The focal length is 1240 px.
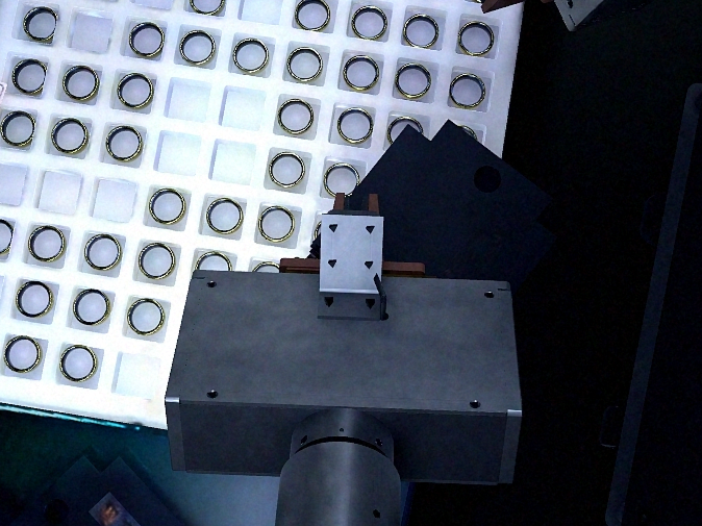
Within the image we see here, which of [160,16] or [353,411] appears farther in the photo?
[160,16]

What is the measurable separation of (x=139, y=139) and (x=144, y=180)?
29 millimetres

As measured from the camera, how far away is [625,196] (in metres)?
1.573

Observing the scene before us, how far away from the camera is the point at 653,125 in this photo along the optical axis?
1585mm

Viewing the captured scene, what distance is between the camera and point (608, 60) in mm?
1598

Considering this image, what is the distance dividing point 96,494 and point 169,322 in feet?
0.380

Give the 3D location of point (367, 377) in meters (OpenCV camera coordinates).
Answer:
(0.007, 0.047, 0.510)

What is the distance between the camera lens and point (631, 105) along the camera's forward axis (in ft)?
5.213

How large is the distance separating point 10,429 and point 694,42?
1116 mm

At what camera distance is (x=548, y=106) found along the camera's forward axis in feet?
5.218

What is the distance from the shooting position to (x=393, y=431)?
1.658 ft

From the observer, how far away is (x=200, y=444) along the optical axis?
514mm

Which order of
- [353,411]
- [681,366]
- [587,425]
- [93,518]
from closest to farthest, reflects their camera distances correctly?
[353,411]
[93,518]
[681,366]
[587,425]

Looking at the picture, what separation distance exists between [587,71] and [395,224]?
0.974 metres

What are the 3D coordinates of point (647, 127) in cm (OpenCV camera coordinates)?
(37.9, -17.3, 158.5)

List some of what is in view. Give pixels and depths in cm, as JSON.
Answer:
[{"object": "ring", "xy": [28, 60], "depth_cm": 80.5}]

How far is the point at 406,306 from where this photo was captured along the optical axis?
21.45 inches

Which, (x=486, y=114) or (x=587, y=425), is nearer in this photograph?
(x=486, y=114)
